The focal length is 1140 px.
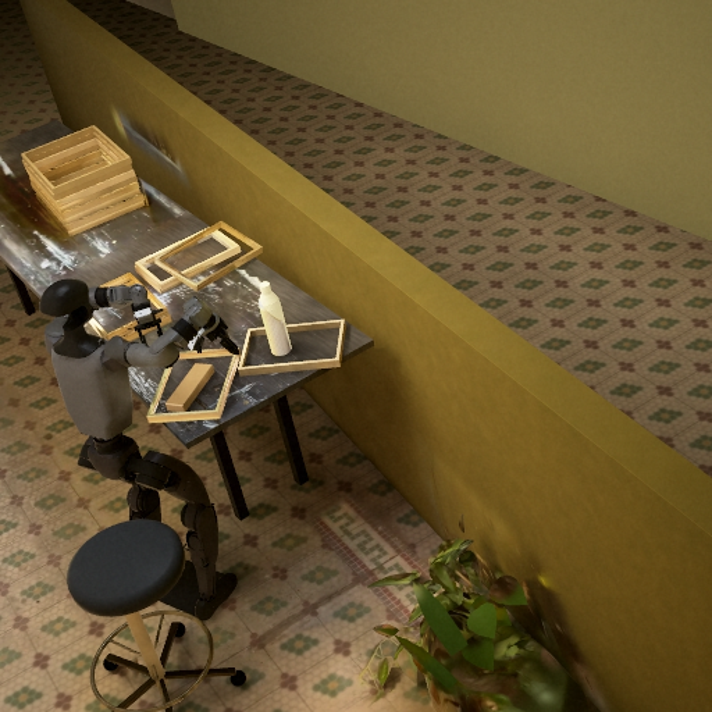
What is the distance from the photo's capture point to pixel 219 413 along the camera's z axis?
325.2 cm

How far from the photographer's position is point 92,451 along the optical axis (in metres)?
3.42

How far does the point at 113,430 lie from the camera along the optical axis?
3.31m

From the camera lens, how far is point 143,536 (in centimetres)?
329.5

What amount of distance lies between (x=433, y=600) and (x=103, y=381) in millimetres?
1101

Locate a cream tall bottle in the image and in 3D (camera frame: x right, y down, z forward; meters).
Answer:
(274, 324), at (-0.242, -0.093, 3.382)

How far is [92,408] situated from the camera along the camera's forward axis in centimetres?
327.4

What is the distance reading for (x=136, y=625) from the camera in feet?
10.98

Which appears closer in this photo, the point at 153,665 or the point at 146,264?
the point at 153,665

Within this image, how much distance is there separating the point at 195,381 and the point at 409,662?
1.06 m

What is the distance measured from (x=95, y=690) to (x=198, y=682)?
318 millimetres

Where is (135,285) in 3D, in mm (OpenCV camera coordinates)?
(-670, -213, 3459)

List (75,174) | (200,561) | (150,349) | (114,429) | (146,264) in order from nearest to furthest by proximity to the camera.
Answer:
1. (150,349)
2. (114,429)
3. (200,561)
4. (146,264)
5. (75,174)

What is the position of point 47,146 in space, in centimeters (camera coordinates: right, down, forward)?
(-122.9, -83.5, 454.1)

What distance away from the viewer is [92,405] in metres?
3.27

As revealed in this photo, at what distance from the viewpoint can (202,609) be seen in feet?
12.34

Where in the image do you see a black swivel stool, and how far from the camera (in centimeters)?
(111, 573), 319.3 centimeters

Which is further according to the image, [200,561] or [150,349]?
[200,561]

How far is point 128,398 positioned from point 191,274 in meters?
0.69
